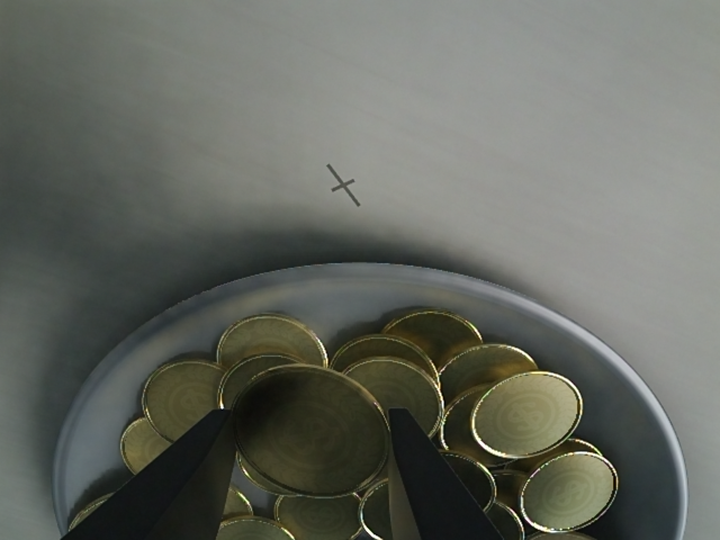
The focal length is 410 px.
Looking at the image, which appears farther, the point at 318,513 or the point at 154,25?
the point at 318,513

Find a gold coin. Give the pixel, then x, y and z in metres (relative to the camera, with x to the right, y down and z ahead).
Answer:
[276,433], at (-0.017, 0.034, 0.084)

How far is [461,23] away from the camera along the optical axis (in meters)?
0.093

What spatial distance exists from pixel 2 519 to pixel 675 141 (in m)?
0.261

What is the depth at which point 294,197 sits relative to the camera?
10.9 centimetres

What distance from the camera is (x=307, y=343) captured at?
0.121 metres

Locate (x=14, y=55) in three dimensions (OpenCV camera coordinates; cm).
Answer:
(-8.4, -5.2, 9.9)

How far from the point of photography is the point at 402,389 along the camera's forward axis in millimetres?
119

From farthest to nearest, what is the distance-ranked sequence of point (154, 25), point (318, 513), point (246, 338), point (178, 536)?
point (318, 513), point (246, 338), point (154, 25), point (178, 536)

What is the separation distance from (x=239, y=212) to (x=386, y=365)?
60 millimetres

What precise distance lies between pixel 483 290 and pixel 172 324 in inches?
3.08

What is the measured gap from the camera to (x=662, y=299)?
11.7 cm

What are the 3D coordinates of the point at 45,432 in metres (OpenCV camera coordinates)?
(-0.110, 0.057, 0.143)

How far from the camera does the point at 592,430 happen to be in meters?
0.131

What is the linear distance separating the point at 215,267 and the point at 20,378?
81 mm

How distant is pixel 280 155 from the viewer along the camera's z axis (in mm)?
105

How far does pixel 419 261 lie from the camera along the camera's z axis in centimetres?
11.5

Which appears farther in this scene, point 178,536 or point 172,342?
point 172,342
